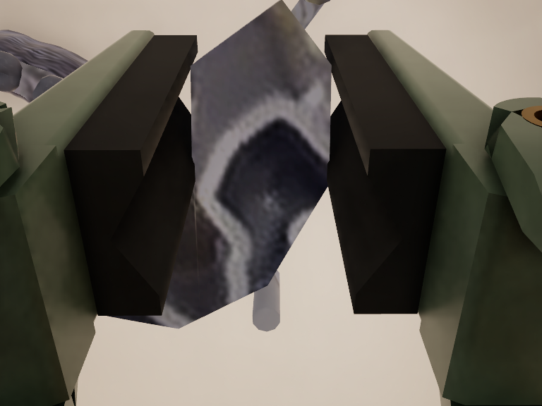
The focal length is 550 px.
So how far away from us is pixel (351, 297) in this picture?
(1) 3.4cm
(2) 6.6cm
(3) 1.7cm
2
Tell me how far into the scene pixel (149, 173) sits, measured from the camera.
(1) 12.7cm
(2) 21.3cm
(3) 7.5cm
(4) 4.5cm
3
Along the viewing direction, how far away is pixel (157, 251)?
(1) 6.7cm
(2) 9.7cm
1
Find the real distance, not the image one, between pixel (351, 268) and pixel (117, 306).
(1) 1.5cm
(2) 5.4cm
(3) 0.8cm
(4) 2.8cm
4
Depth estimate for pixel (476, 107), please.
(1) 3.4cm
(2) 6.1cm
2
